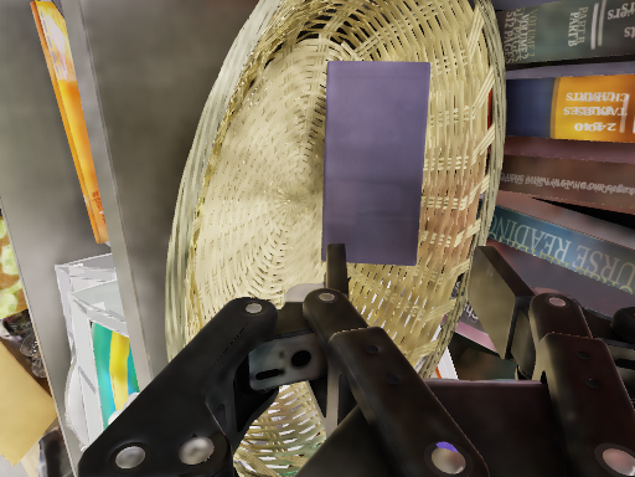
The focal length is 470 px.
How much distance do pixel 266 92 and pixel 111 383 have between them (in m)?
0.318

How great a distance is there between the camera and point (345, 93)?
0.554 ft

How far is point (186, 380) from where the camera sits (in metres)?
0.090

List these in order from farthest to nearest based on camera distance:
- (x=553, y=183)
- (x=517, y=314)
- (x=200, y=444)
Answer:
(x=553, y=183), (x=517, y=314), (x=200, y=444)

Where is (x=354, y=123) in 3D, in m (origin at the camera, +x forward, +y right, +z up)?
(0.171, 0.013, 0.042)

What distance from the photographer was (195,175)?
0.134m

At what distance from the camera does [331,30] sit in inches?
8.98

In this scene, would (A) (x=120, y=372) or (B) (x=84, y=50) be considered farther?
(A) (x=120, y=372)

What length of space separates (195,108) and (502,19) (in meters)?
0.152

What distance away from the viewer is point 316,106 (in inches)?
9.22

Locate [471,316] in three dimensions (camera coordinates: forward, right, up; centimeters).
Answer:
(27.1, 9.0, -4.5)

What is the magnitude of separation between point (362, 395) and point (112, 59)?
0.516 ft

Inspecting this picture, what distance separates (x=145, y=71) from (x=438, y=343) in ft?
0.602

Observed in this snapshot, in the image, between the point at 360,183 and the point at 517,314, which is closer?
the point at 517,314

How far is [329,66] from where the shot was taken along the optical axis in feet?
0.550

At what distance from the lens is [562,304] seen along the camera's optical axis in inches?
4.69

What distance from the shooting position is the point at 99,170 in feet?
0.639
